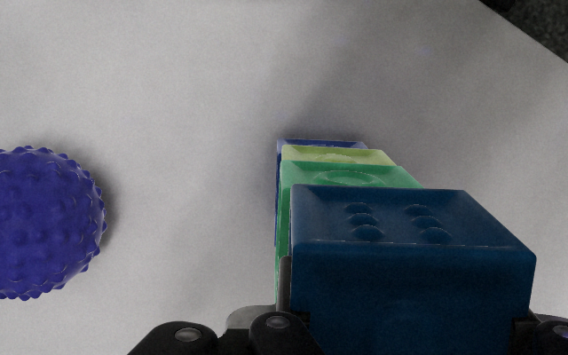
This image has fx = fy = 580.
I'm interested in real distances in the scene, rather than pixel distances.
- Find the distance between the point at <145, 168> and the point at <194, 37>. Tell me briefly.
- The distance is about 3.4 inches.
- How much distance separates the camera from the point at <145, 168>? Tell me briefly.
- I'd estimate 14.3 inches.
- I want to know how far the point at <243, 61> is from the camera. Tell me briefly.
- I'd say 13.7 inches.
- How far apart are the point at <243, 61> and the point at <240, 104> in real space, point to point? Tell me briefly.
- Straight line: 1.0 inches.
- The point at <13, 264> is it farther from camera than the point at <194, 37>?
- No
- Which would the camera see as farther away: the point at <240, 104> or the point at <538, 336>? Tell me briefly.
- The point at <240, 104> sits farther back.
